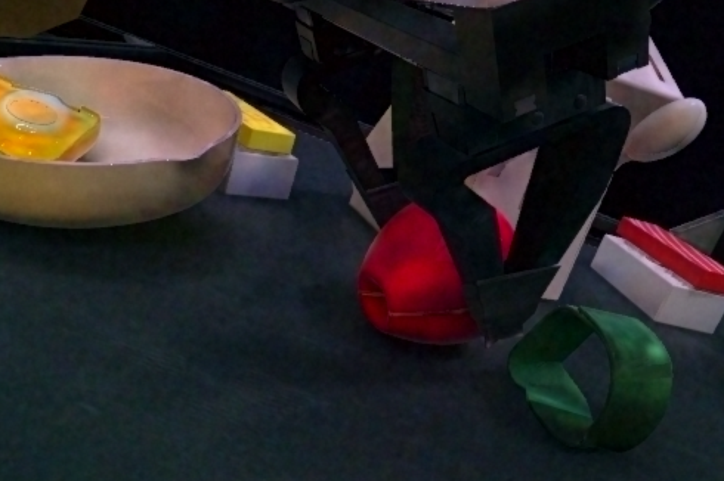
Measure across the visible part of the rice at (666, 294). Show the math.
Actual size ≈ 7.6 cm
Edges: (595, 256), (718, 323)
Apparent size = √((718 - 595)² + (323 - 256)²) = 140 px
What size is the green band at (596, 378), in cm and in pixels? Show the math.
Actual size ≈ 4.9 cm
Edges: (539, 321), (651, 432)
Apparent size = √((651 - 539)² + (432 - 321)²) = 158 px
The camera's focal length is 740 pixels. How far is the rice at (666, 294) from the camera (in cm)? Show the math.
Depth = focal length · actual size / apparent size = 740 · 7.6 / 140 = 40.2 cm
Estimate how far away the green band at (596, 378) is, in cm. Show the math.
Depth = focal length · actual size / apparent size = 740 · 4.9 / 158 = 22.9 cm
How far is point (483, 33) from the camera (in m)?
0.139
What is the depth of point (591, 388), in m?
0.270
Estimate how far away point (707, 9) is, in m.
0.452
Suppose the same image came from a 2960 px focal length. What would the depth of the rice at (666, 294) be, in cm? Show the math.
Depth = focal length · actual size / apparent size = 2960 · 7.6 / 140 = 160.7 cm
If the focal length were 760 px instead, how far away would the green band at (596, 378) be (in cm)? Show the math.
Depth = focal length · actual size / apparent size = 760 · 4.9 / 158 = 23.6 cm
